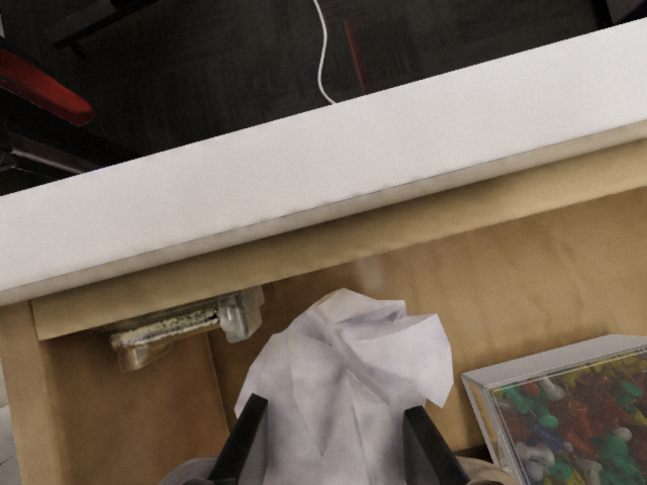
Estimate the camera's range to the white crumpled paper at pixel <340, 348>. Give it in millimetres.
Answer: 85
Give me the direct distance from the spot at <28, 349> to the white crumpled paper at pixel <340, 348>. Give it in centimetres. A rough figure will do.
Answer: 9
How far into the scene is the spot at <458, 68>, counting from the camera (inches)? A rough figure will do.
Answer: 35
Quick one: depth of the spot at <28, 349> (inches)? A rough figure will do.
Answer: 3
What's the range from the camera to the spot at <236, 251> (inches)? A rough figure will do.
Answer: 3
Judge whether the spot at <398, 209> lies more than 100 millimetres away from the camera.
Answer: no
